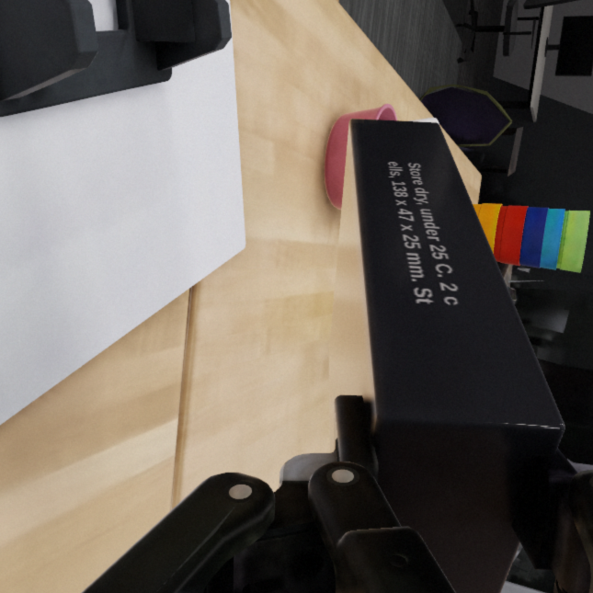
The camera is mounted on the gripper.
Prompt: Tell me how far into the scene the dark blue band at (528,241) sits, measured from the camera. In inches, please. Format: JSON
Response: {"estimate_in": 35.7}

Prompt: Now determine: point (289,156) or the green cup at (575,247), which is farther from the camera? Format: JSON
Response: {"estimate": "green cup at (575,247)"}

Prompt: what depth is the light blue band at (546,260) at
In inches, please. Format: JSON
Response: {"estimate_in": 35.9}

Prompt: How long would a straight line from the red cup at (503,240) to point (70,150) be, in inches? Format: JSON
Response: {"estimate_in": 28.7}

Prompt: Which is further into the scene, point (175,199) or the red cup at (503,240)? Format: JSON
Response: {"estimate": "red cup at (503,240)"}

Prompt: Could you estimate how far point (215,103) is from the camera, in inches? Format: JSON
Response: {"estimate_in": 16.9}

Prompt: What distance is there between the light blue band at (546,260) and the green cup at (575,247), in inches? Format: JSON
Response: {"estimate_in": 1.7}

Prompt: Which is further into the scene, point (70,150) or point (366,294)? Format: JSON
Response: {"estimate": "point (70,150)"}

